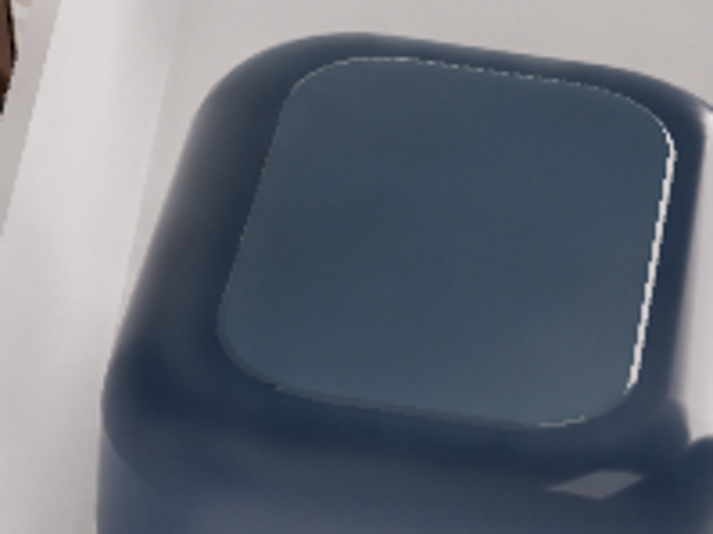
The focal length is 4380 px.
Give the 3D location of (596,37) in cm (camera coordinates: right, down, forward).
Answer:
(2.3, -2.2, 41.1)

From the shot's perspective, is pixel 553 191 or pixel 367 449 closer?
pixel 367 449

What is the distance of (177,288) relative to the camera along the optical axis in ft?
1.09

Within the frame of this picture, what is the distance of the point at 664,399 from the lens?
325 millimetres

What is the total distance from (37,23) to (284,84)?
0.02 m

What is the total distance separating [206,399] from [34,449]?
29mm

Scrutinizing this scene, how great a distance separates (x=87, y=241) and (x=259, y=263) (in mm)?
41

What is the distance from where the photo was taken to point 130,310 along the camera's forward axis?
1.095ft

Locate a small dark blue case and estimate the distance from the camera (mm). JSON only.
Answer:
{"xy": [449, 439], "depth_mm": 319}

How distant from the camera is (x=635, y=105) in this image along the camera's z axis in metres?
0.36

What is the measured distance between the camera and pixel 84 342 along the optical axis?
1.190 feet

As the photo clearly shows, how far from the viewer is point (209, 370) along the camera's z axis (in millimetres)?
324

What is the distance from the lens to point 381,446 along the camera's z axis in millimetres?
318

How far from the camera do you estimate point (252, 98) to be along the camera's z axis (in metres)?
0.35

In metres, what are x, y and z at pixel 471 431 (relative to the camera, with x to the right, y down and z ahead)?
(0.008, 0.012, 0.320)
